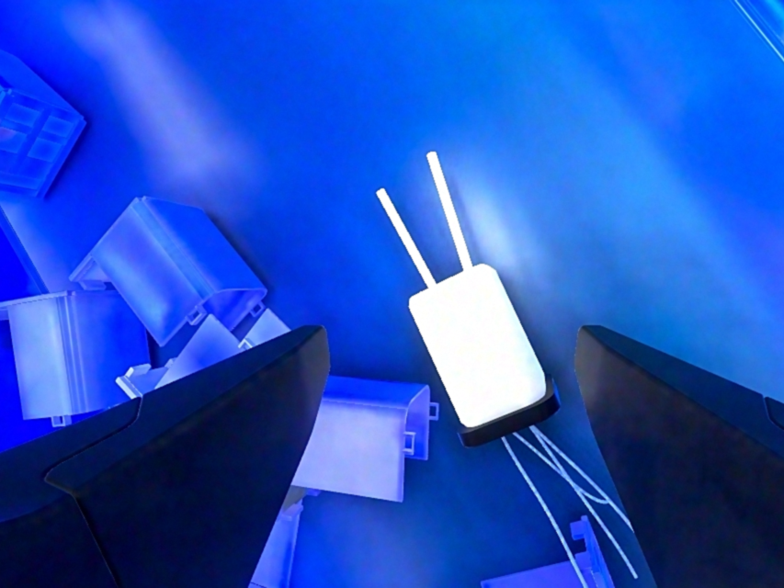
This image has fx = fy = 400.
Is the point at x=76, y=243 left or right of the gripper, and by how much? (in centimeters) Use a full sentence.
The left/right displacement of the point at x=76, y=243 relative to the tool tip is 14.8 cm left.
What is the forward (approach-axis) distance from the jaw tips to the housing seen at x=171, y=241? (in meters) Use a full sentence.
The gripper's remaining advance to be level with the housing seen at x=171, y=241 is 0.042 m.
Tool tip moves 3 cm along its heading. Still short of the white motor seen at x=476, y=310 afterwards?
No.
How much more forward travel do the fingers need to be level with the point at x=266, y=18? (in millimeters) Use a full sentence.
In the pointing direction, the distance still to close between the jaws and the point at x=266, y=18 is 91 mm.
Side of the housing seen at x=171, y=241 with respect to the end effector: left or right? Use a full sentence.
Horizontally, the housing seen at x=171, y=241 is offset from the gripper to the left.
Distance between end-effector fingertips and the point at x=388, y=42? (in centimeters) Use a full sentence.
Right now, the point at x=388, y=42 is 10.6 cm from the gripper tips.
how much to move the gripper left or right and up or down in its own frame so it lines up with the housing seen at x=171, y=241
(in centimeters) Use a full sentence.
Aligning the claw with the housing seen at x=171, y=241 in the tool frame takes 8.3 cm left and 1.2 cm up.
